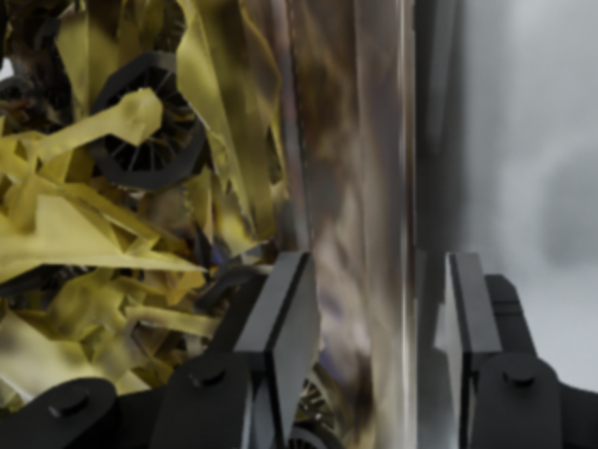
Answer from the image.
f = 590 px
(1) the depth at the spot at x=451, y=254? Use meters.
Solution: 0.123 m
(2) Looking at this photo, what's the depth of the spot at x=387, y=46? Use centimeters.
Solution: 12.0 cm
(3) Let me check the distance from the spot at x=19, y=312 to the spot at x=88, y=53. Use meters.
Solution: 0.074 m
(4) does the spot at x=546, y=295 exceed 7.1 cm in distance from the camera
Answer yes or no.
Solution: yes
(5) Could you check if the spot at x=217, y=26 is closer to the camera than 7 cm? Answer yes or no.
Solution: no
